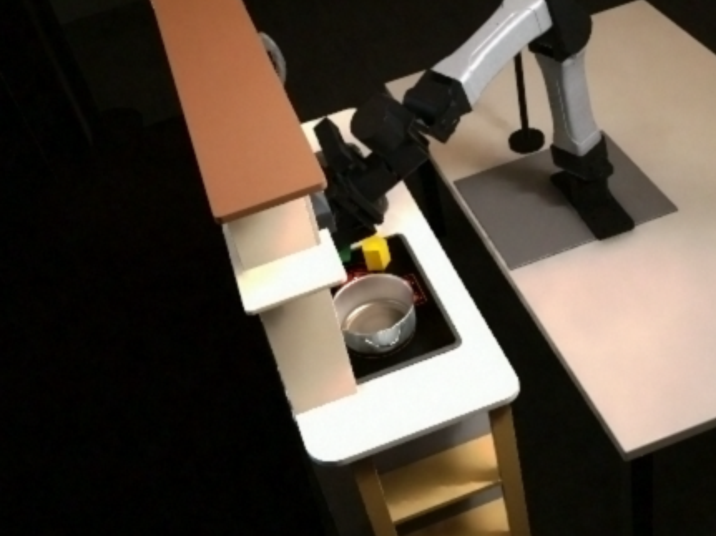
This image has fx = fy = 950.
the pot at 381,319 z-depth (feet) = 5
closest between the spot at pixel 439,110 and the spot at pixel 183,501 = spot at pixel 439,110
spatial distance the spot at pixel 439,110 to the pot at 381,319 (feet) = 1
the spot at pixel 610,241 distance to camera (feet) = 5
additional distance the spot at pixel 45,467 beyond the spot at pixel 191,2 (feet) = 2
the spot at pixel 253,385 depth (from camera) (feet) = 7
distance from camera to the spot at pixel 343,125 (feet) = 6
